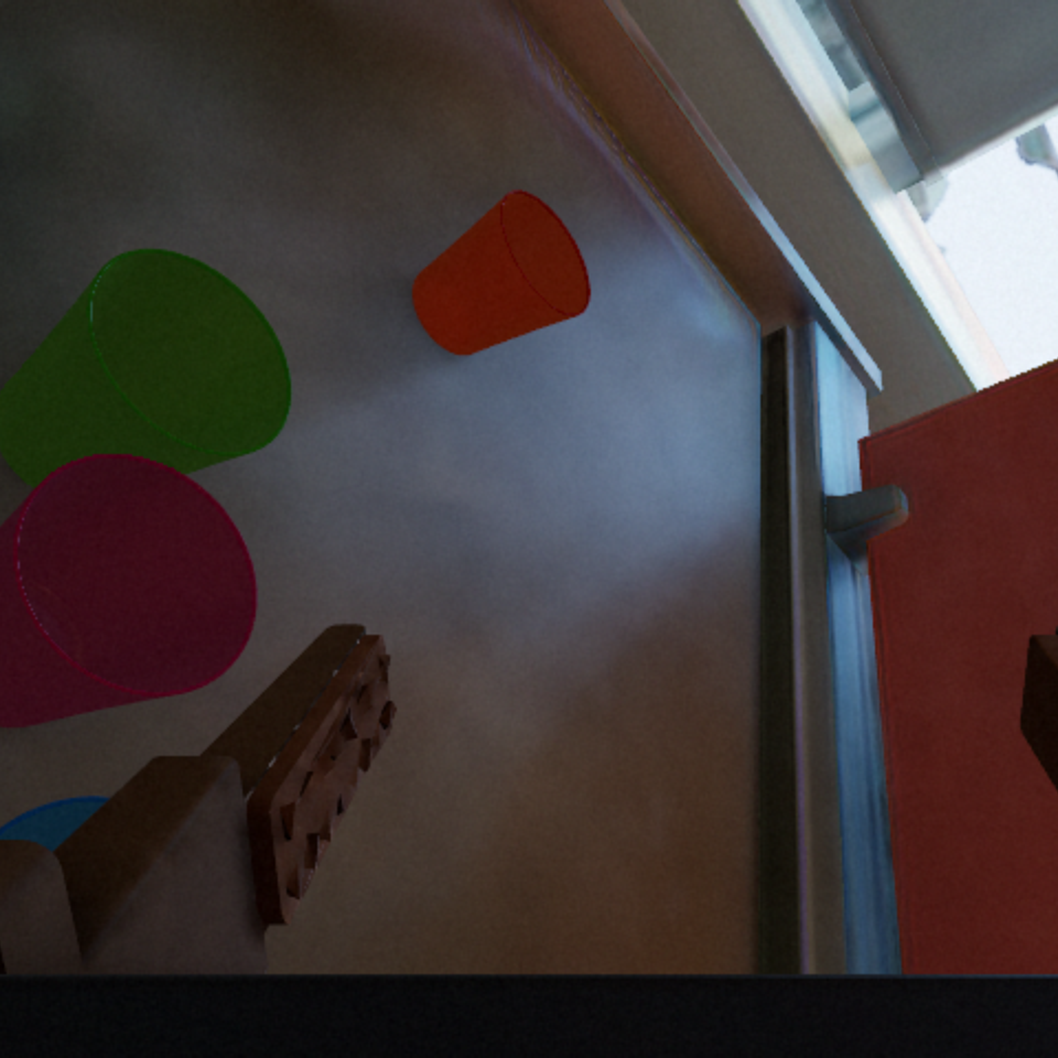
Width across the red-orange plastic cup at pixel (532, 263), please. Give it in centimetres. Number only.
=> 6.8
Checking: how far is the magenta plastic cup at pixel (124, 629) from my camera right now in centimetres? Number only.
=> 38.3
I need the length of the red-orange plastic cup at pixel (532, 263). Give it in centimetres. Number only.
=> 10.5
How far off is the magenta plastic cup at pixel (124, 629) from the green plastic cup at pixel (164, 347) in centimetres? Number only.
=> 11.3
